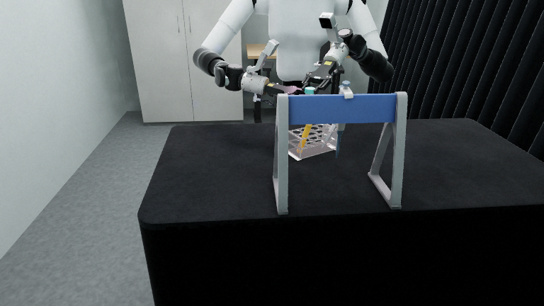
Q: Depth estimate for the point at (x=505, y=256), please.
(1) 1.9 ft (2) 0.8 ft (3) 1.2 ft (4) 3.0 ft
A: (4) 3.0 ft
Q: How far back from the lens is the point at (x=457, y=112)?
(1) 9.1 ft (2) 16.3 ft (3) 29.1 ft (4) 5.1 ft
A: (4) 5.1 ft
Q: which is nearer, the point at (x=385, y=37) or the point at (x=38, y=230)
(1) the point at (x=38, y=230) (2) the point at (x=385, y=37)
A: (1) the point at (x=38, y=230)
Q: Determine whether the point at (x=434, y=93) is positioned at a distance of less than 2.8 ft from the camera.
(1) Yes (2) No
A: (2) No
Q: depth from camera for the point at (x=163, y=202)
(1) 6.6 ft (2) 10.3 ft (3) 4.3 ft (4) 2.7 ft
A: (4) 2.7 ft
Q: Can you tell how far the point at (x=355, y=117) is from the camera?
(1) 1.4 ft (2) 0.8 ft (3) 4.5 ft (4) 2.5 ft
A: (4) 2.5 ft
